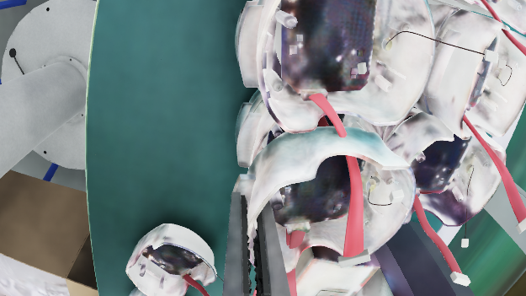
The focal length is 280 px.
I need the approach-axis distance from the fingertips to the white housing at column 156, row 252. about 7.5 centimeters
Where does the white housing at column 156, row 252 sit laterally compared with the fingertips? left: 8.6 centimeters
